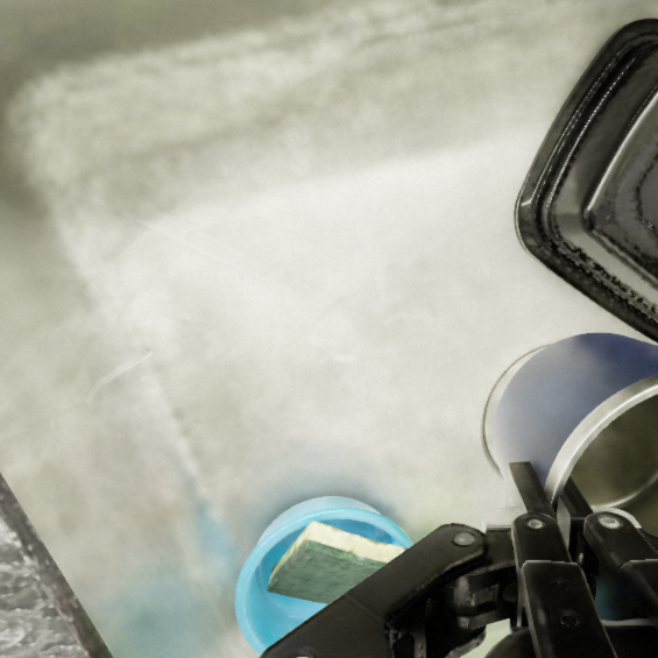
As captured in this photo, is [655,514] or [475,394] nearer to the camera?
[655,514]

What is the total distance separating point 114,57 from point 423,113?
0.15m

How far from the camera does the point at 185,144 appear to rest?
1.036ft

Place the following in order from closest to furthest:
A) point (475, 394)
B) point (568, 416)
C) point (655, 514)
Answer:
point (568, 416) < point (655, 514) < point (475, 394)

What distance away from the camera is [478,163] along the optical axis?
319mm

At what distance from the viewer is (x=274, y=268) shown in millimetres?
328

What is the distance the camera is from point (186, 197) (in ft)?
1.05

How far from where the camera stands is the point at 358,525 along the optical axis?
361mm

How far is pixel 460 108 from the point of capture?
1.028 ft

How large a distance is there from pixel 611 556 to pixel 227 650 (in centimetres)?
31.2

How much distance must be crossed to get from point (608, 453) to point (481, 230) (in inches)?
6.77

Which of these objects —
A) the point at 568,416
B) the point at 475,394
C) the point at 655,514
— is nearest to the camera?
the point at 568,416

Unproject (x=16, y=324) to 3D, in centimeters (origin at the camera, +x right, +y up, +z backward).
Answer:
(-13.1, -0.2, -26.1)

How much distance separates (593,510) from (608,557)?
1.25 inches

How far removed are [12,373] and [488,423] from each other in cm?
27.2

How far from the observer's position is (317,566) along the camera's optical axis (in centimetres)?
30.9

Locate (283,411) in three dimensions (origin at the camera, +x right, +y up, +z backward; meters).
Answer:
(-0.026, -0.056, -0.342)

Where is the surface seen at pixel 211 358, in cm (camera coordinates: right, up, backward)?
(-6.6, -2.1, -33.6)

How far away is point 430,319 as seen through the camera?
337 mm

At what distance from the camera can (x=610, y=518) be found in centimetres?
11.0

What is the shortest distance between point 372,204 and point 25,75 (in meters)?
0.17
